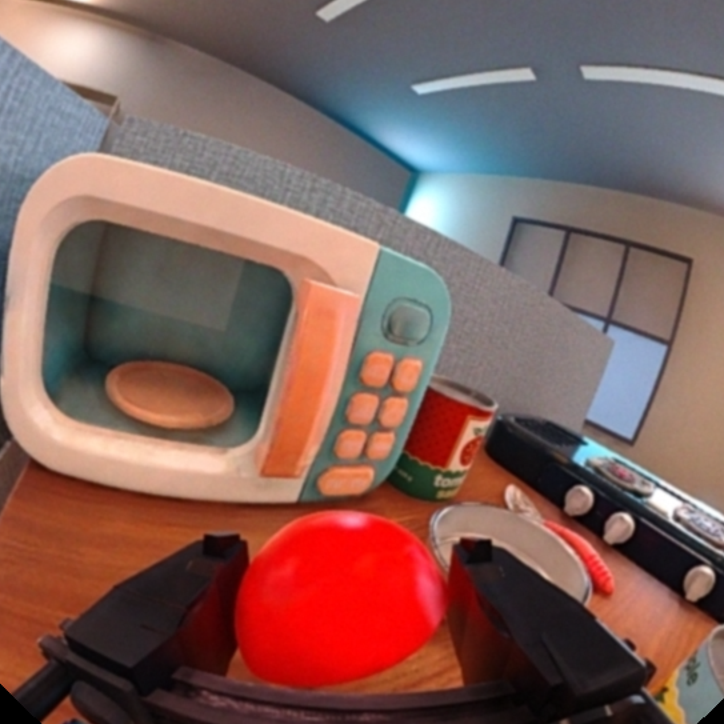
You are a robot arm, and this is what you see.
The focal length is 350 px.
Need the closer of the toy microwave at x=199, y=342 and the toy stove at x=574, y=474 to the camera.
That's the toy microwave.
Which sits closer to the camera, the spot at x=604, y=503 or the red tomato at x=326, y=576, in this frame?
I'd say the red tomato at x=326, y=576.
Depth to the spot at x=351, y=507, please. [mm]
About 207 mm.
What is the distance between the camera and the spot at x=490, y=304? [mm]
Maybe 353 mm.
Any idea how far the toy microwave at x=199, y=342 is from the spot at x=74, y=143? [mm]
Around 167 mm, point to point.
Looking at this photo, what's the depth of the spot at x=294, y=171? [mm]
Roughly 227 mm.
